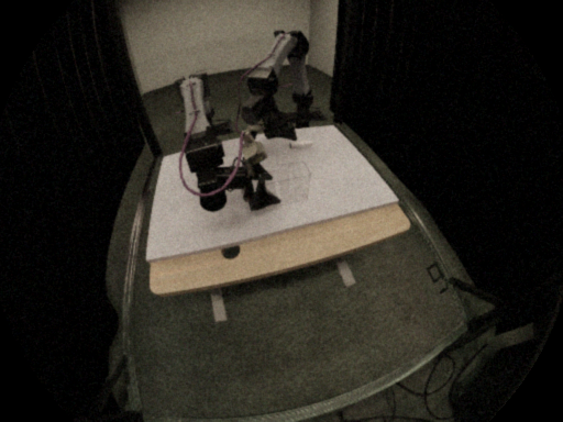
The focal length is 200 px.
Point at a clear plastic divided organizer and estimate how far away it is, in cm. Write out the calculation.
Position in the image: (296, 184)
Endpoints: (282, 164), (291, 203)
Size in pixels = √((291 − 282)² + (203 − 164)²) = 40 px
True size ≈ 11.0 cm
Depth = focal length × true size / size in pixels = 200 × 11.0 / 40 = 55.0 cm
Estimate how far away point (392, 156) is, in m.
1.523
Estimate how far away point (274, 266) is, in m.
0.490
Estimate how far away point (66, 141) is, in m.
0.690
